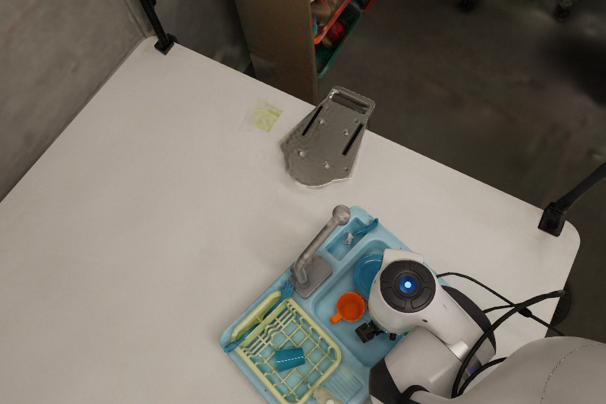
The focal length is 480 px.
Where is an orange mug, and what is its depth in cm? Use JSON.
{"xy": [347, 304], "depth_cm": 98.1}
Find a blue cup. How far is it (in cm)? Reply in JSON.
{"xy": [288, 355], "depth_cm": 91.1}
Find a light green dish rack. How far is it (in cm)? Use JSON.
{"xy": [248, 321], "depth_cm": 92.1}
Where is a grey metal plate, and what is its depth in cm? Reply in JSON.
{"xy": [314, 151], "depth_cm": 115.2}
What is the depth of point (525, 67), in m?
2.100
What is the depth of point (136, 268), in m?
1.090
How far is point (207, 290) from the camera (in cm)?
105.7
